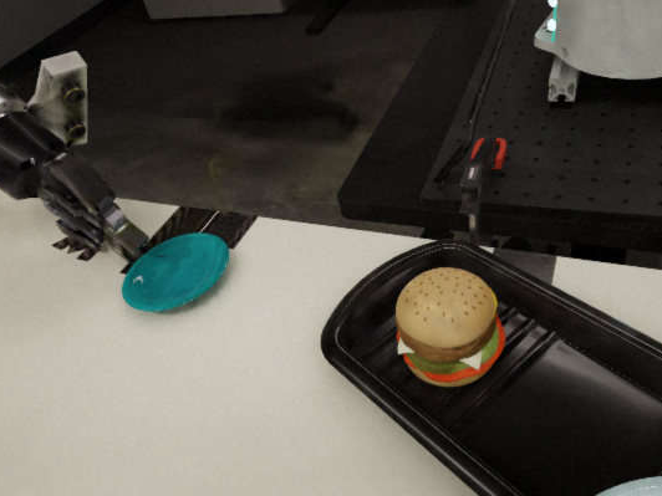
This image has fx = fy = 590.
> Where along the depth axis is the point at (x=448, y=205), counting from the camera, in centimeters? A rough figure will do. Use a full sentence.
The z-distance from the camera to the point at (x=448, y=205) is 55 cm.
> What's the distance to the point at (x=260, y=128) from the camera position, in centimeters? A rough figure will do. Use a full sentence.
From the lens, the point at (x=260, y=128) is about 231 cm away.
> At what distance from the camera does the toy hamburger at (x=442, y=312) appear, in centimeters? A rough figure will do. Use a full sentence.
The range from the camera to the toy hamburger at (x=442, y=312) is 38 cm.
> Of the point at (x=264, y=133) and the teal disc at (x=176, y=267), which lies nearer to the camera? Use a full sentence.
Between the point at (x=264, y=133) and the teal disc at (x=176, y=267), the one more in the foreground is the teal disc at (x=176, y=267).
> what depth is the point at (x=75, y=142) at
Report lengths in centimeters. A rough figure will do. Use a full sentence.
From the viewpoint of this photo, the point at (x=75, y=142) is 67 cm away.
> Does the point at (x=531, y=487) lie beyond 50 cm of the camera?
no
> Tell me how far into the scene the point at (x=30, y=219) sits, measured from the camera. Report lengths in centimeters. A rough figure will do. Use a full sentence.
Along the camera's viewing axis, the point at (x=30, y=219) is 69 cm out.
